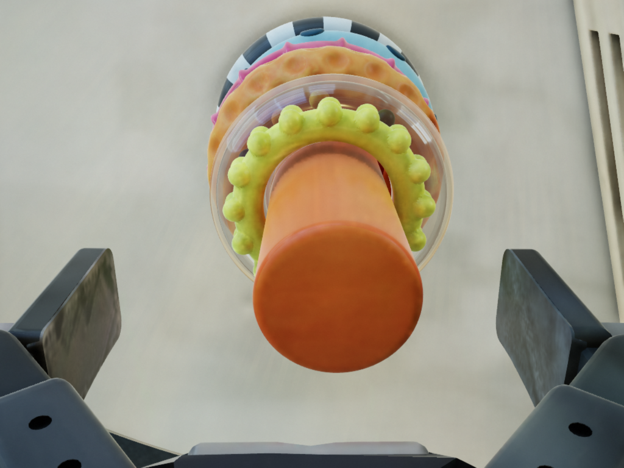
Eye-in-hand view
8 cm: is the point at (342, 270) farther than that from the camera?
yes

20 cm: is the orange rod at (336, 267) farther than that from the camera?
no

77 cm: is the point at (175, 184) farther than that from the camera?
no

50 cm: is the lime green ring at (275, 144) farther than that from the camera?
no

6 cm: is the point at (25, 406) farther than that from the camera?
yes

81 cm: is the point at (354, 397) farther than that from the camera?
no

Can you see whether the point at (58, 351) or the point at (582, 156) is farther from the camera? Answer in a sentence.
Between the point at (58, 351) and the point at (582, 156), the object deeper in the scene is the point at (582, 156).

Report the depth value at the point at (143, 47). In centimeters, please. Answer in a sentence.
The estimated depth of the point at (143, 47) from the camera is 30.2 cm.

